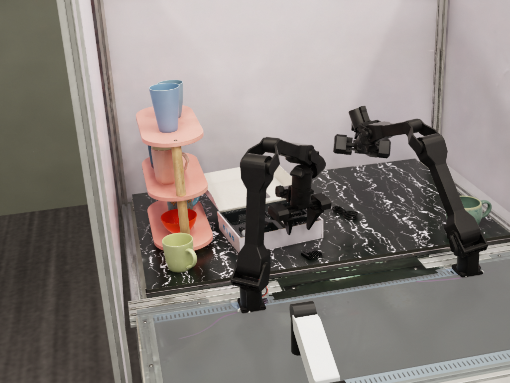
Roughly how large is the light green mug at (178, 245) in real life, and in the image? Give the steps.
Real span ≈ 11.8 cm
Edge pixels: (176, 232), (183, 271)
Apparent span = √((183 - 176)² + (271 - 232)²) = 40 px
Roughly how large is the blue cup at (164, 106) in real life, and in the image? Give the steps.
Real span ≈ 14.8 cm
Edge pixels: (164, 82), (164, 132)
Apparent span = 132 - 82 = 50 px
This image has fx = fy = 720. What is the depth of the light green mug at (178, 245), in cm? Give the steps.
Depth = focal length × real span / apparent span = 720 × 11.8 / 40 = 212.4 cm
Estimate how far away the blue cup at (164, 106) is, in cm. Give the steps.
Depth = focal length × real span / apparent span = 720 × 14.8 / 50 = 213.1 cm
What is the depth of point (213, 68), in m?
2.532
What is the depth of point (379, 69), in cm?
268.1
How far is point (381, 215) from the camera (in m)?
2.359
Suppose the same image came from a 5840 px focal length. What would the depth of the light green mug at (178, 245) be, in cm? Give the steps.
Depth = focal length × real span / apparent span = 5840 × 11.8 / 40 = 1722.8 cm
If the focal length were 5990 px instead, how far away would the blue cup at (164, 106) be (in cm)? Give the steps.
Depth = focal length × real span / apparent span = 5990 × 14.8 / 50 = 1773.0 cm
